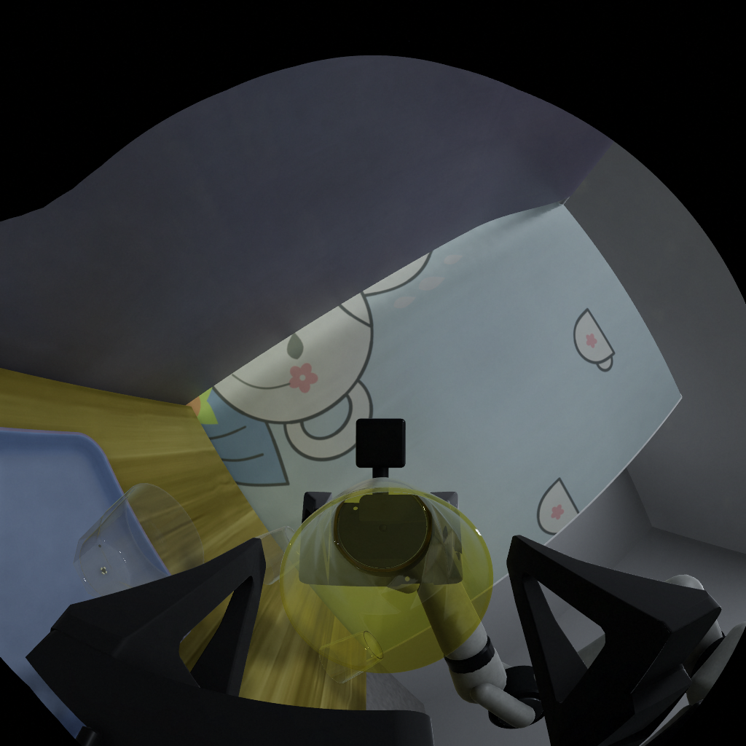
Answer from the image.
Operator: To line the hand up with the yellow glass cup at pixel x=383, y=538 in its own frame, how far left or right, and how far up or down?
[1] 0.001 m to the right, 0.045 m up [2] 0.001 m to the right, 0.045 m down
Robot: 2
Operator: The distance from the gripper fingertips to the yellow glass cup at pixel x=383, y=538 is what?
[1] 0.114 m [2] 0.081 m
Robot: 2
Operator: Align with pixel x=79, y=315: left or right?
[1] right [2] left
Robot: 2
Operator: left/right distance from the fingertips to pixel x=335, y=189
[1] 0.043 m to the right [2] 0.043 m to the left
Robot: 2
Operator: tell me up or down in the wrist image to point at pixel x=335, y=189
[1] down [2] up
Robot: 2
